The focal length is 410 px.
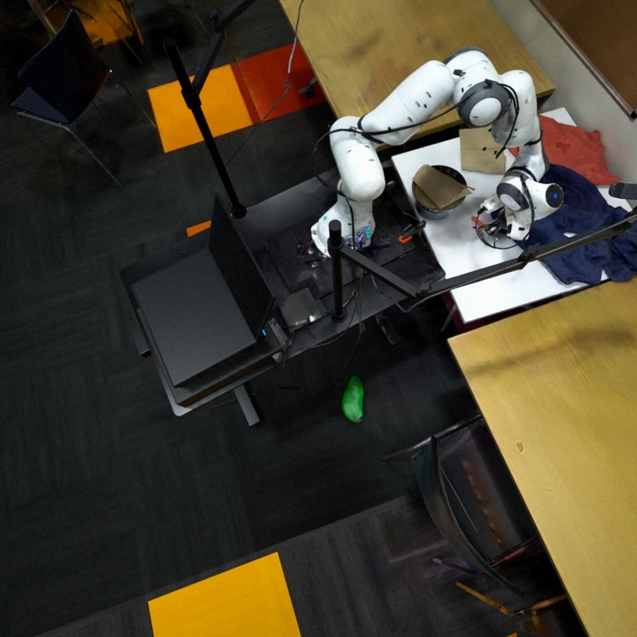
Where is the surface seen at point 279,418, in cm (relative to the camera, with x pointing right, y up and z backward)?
(-19.6, -50.6, -208.6)

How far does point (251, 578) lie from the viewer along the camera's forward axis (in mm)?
1856

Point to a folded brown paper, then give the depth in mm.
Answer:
[429, 177], 1508 mm

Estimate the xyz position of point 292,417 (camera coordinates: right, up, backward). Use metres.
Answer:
(-0.130, -0.499, -2.084)

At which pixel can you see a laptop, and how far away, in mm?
[203, 314], 1247 mm

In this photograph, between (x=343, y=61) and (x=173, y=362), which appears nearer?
(x=173, y=362)

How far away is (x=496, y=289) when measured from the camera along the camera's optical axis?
1.480m

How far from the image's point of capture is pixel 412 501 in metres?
1.918

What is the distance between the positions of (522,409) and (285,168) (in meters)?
1.975

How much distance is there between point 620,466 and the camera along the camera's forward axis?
1255 mm

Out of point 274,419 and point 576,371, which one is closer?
point 576,371

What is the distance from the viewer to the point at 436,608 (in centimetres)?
177.3

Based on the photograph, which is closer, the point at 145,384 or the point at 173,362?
the point at 173,362

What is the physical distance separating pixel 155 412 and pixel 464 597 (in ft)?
5.496

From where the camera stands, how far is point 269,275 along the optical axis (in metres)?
1.464

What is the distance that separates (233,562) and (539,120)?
6.762 feet

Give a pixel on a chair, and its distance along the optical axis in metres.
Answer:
[483, 511], 1.487 metres

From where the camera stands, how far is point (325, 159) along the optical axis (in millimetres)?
2612

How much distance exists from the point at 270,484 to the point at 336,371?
0.640 meters

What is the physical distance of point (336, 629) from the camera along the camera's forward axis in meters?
1.771
